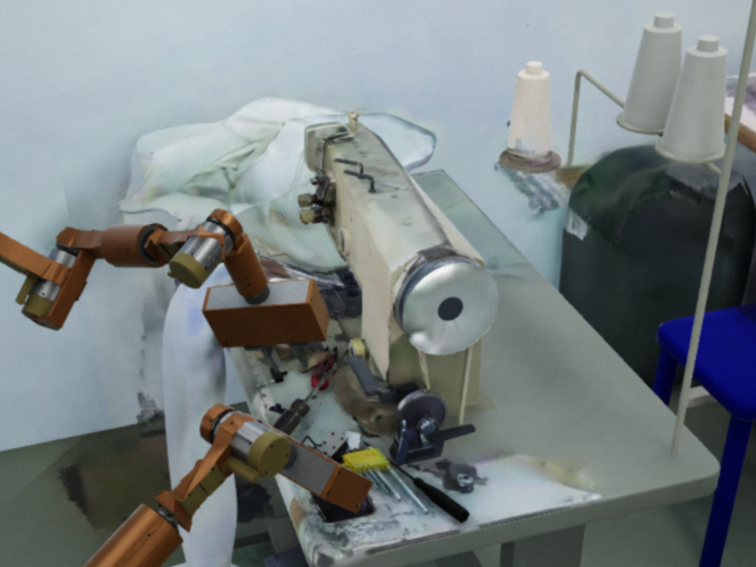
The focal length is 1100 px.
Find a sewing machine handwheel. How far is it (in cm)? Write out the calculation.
Location: (471, 302)
Edges: (410, 342), (484, 269)
Size in pixels = √((484 - 410)² + (342 - 269)²) = 104 px
Physical size ≈ 13.2 cm
Distance = focal length × physical size / size in pixels = 1100 × 13.2 / 104 = 139.6 cm
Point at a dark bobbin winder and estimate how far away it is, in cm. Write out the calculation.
Location: (418, 429)
Edges: (389, 450), (448, 408)
Size in pixels = √((448 - 389)² + (450 - 408)²) = 72 px
Physical size ≈ 10.0 cm
Distance = focal length × physical size / size in pixels = 1100 × 10.0 / 72 = 152.8 cm
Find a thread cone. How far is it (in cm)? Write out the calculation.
Location: (526, 96)
Edges: (529, 62), (529, 159)
Size in pixels = 159 - 62 = 97 px
Physical size ≈ 13.6 cm
Distance = focal length × physical size / size in pixels = 1100 × 13.6 / 97 = 154.2 cm
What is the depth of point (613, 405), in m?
1.592
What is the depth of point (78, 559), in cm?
254.9
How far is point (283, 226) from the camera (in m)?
2.036
